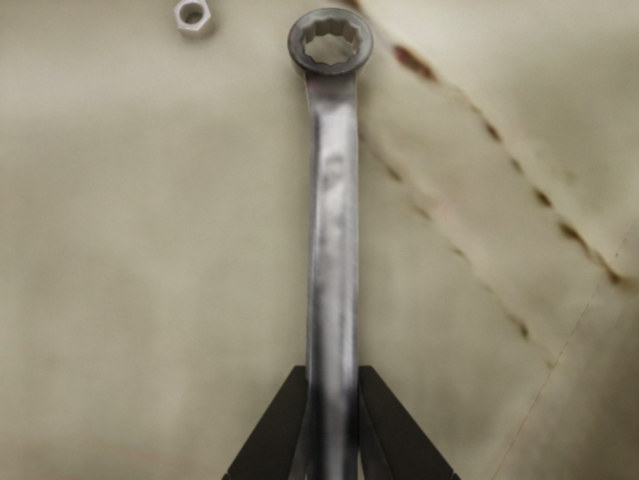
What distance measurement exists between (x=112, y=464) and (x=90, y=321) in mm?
49

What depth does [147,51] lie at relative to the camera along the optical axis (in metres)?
0.107

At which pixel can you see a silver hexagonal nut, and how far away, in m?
(208, 23), 0.105 m

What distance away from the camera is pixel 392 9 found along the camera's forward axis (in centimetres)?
10.8

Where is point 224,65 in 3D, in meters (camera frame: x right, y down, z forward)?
(-0.031, -0.056, 0.106)

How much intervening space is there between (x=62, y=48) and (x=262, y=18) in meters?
0.066

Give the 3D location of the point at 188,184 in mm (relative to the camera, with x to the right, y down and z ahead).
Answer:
(-43, -18, 108)

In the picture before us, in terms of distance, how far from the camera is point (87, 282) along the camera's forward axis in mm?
106

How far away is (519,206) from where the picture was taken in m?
0.112

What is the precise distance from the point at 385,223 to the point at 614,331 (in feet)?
0.274

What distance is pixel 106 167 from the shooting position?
4.13 inches

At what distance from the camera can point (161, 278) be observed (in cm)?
10.9

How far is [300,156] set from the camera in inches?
4.27

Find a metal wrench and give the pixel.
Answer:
(337, 330)

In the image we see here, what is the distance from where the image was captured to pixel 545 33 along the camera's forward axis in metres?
0.106
